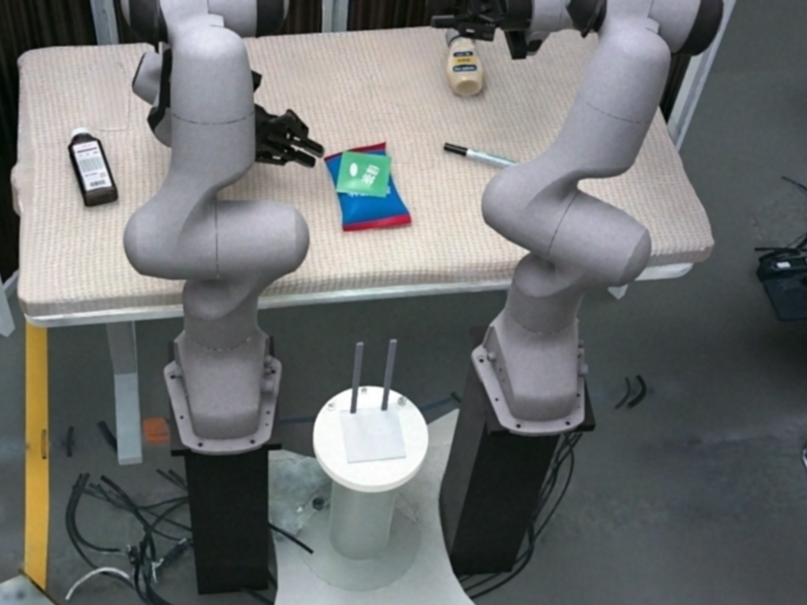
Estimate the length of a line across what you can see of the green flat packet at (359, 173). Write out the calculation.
Actual size ~ 8.8 cm
Endpoints: (339, 171), (388, 177)
Size in pixels = sqrt((388 - 339)**2 + (177 - 171)**2) = 49 px
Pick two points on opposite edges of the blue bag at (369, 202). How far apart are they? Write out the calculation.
Actual size ~ 10.8 cm
Endpoints: (340, 207), (400, 197)
Size in pixels = sqrt((400 - 340)**2 + (207 - 197)**2) = 61 px
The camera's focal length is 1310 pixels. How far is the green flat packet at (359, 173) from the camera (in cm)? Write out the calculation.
Depth = focal length * actual size / size in pixels = 1310 * 8.8 / 49 = 235.3 cm
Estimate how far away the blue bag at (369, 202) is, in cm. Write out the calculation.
Depth = focal length * actual size / size in pixels = 1310 * 10.8 / 61 = 231.9 cm
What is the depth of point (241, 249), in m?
1.785
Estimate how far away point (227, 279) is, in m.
1.828
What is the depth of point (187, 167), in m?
1.727
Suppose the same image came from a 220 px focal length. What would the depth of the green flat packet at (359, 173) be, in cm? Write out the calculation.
Depth = focal length * actual size / size in pixels = 220 * 8.8 / 49 = 39.5 cm
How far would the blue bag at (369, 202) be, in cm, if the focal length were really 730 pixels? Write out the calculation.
Depth = focal length * actual size / size in pixels = 730 * 10.8 / 61 = 129.2 cm
